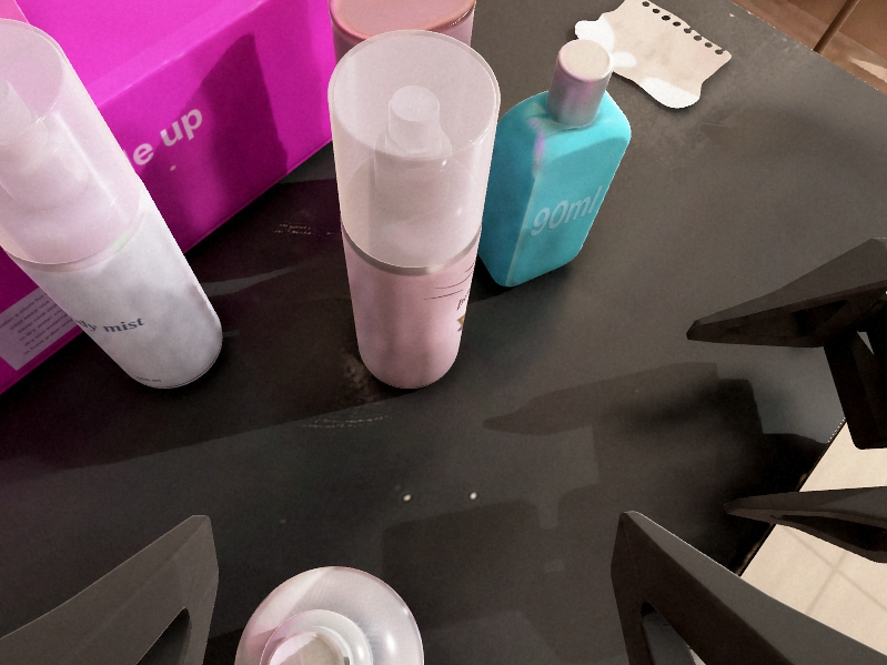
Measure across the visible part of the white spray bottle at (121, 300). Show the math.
Physical size ≈ 4.9 cm
Edges: (79, 325), (188, 263)
Apparent size = sqrt((188 - 79)^2 + (325 - 263)^2) = 125 px
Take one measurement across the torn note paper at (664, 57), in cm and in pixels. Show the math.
Physical size ≈ 8.3 cm
Edges: (602, 14), (702, 83)
Apparent size = sqrt((702 - 602)^2 + (83 - 14)^2) = 121 px
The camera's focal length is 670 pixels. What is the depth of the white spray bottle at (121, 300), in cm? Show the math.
Distance from the camera = focal length * physical size / apparent size = 670 * 4.9 / 125 = 26.3 cm
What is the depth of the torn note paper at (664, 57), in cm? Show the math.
Distance from the camera = focal length * physical size / apparent size = 670 * 8.3 / 121 = 46.0 cm
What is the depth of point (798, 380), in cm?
35.4
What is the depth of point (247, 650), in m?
0.17
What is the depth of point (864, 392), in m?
0.29
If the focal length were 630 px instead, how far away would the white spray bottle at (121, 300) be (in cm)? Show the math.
Distance from the camera = focal length * physical size / apparent size = 630 * 4.9 / 125 = 24.7 cm
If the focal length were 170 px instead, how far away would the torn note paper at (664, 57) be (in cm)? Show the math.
Distance from the camera = focal length * physical size / apparent size = 170 * 8.3 / 121 = 11.7 cm
